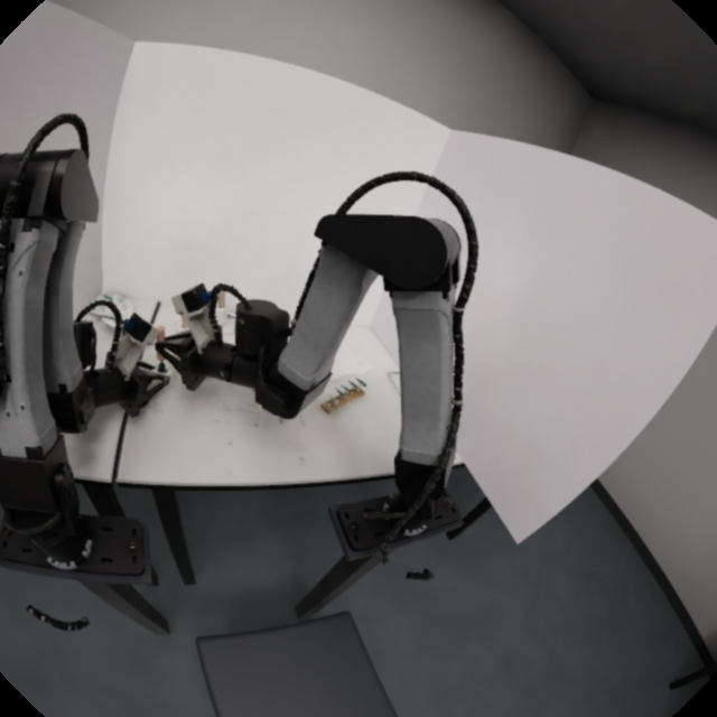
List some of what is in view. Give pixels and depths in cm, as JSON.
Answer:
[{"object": "wooden strip", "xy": [352, 394], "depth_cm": 66.2}]

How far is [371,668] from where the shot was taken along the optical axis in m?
0.448

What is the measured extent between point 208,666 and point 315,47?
2287mm

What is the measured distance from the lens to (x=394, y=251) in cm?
26.8

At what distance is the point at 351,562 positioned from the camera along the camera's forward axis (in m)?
0.535

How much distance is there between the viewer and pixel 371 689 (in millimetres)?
407

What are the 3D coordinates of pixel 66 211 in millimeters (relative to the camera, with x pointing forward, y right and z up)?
(173, -238, 120)

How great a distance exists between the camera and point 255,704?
0.326 metres

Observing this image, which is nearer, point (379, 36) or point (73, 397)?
point (73, 397)

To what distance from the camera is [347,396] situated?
2.159ft

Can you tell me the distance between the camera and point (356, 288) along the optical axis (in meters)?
0.325

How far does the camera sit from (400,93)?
4.723ft

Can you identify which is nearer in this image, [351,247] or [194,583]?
[351,247]

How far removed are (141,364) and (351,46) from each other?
1.840 m

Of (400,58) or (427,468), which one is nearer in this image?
(427,468)

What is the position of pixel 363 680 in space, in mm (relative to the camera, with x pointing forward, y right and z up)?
(421, 10, -629)

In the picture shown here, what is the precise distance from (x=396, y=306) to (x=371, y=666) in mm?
682

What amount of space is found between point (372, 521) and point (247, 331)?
309 millimetres
